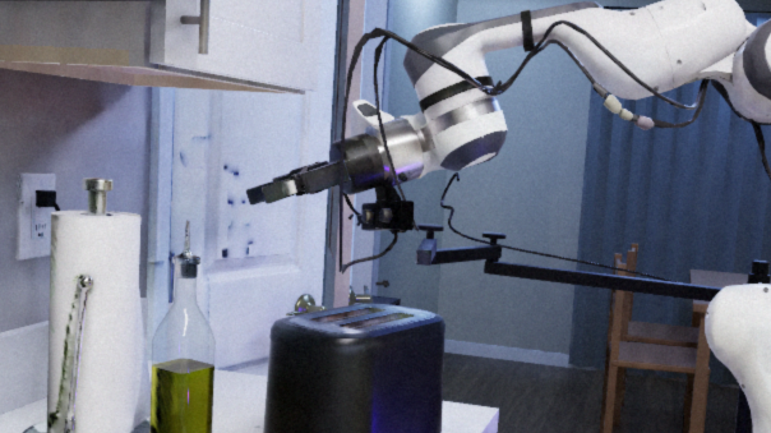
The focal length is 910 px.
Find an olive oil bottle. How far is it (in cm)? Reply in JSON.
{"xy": [188, 340], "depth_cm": 106.0}
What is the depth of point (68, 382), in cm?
111.2
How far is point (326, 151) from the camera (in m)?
2.033
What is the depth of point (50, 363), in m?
1.126
